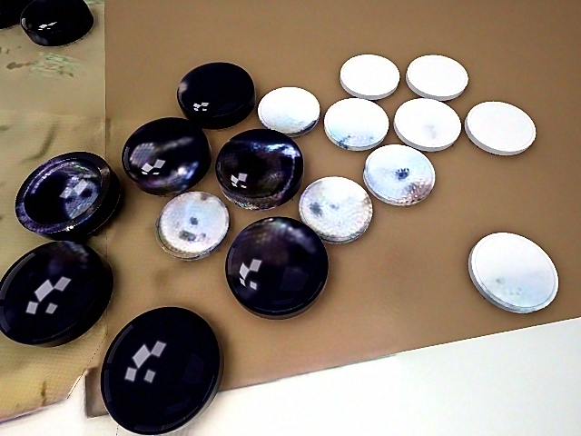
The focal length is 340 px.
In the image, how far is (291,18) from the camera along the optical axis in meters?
0.34

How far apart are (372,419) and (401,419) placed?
15 millimetres

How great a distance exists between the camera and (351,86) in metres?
0.28

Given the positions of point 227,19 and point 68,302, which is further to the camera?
point 227,19

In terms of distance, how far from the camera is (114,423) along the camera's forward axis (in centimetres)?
18.0

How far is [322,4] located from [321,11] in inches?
0.48

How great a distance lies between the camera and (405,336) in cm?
19.6

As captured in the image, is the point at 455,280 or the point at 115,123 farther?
the point at 115,123

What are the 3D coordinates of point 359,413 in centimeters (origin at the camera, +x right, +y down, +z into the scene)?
(3.6, 10.4, 18.0)

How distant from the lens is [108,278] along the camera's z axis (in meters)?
0.21

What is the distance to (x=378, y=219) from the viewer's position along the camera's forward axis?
0.23m

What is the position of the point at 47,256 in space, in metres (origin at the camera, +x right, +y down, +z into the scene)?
(-0.146, 0.023, 0.203)

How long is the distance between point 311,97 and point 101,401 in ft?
0.82

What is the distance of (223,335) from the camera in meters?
0.20

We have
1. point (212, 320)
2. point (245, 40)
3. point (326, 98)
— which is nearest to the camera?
point (212, 320)

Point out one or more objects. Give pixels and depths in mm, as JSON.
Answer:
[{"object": "round black disc", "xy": [45, 302], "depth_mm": 189}, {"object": "white disc", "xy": [208, 226], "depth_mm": 226}]

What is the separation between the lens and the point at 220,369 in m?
0.18

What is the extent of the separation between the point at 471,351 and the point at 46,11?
44.5 centimetres
